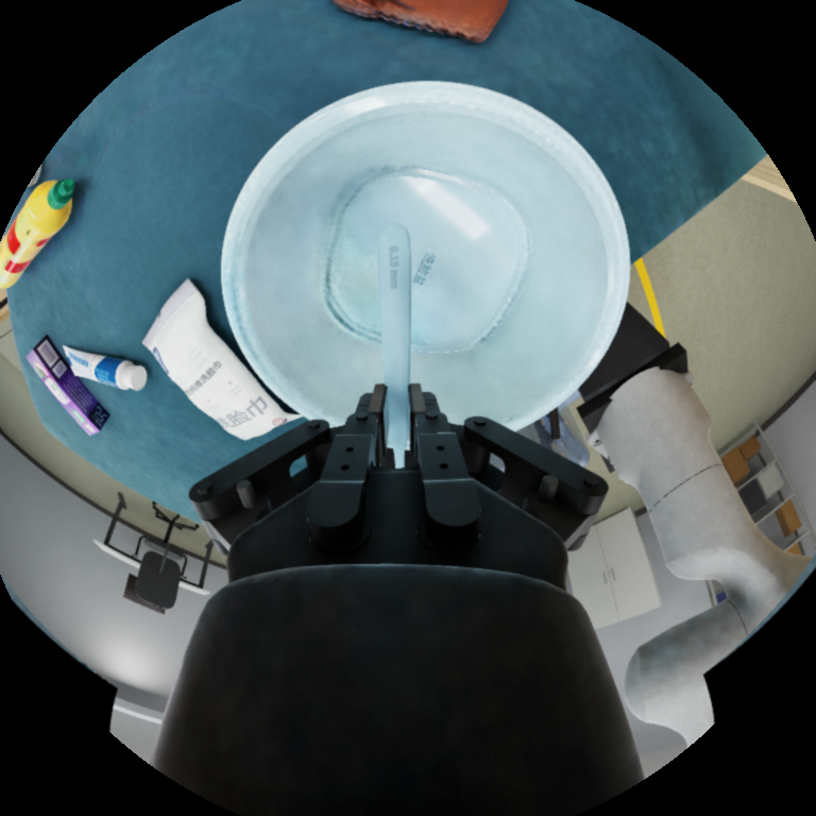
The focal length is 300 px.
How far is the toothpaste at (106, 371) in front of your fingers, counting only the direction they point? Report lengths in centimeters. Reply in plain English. Depth-wise, along the approach, the toothpaste at (106, 371) lies in front of the fingers by 10.6 centimeters.
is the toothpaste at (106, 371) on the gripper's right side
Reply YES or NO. NO
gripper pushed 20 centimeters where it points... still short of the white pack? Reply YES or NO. NO
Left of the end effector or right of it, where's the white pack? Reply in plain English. The white pack is positioned to the gripper's left.
